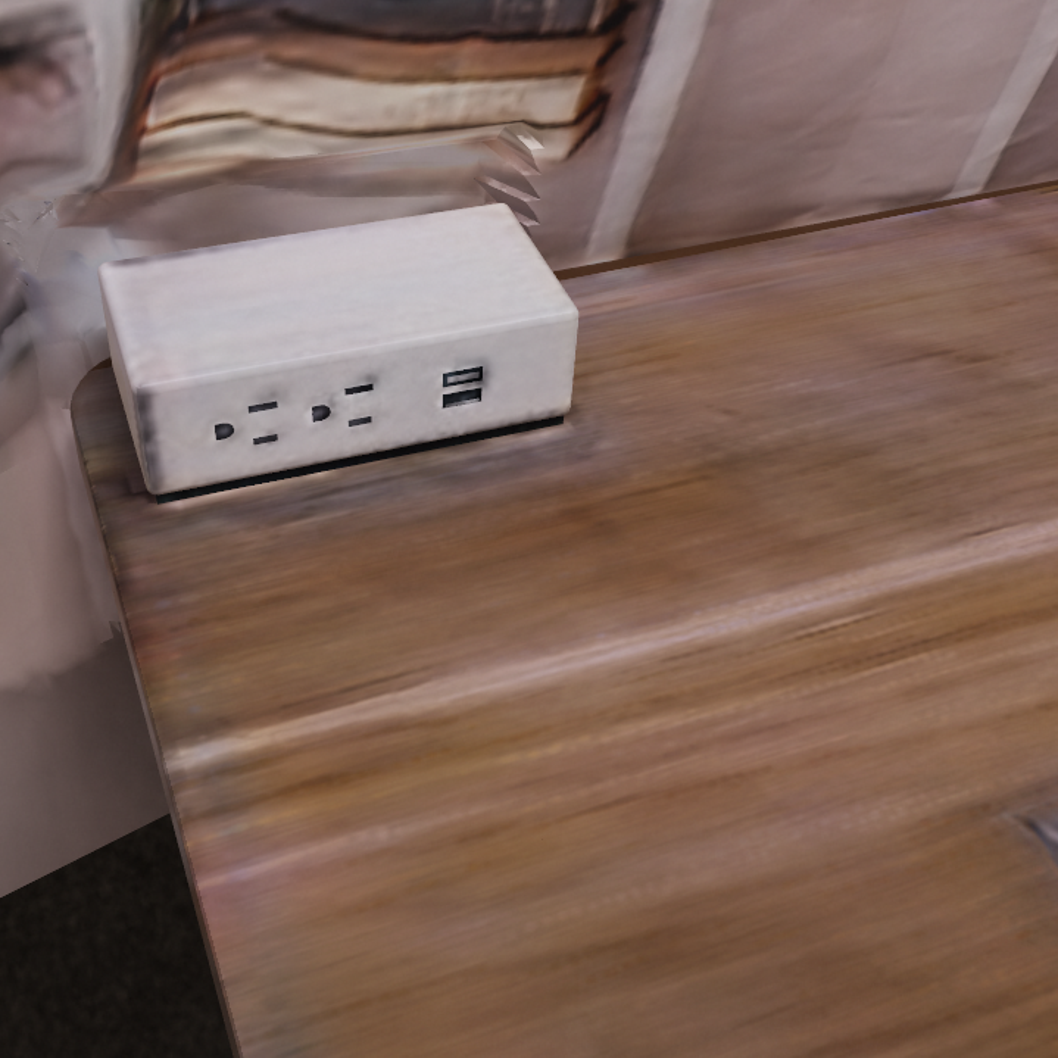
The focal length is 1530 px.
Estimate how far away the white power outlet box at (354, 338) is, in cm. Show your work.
Real size ≈ 14.2 cm
Edge pixels: (117, 386), (569, 296)
Apparent size = √((569 - 117)² + (386 - 296)²) = 461 px
Distance = focal length × real size / apparent size = 1530 × 14.2 / 461 = 47.1 cm
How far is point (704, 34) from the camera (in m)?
0.509
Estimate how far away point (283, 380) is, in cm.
45.7
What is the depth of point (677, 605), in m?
0.457
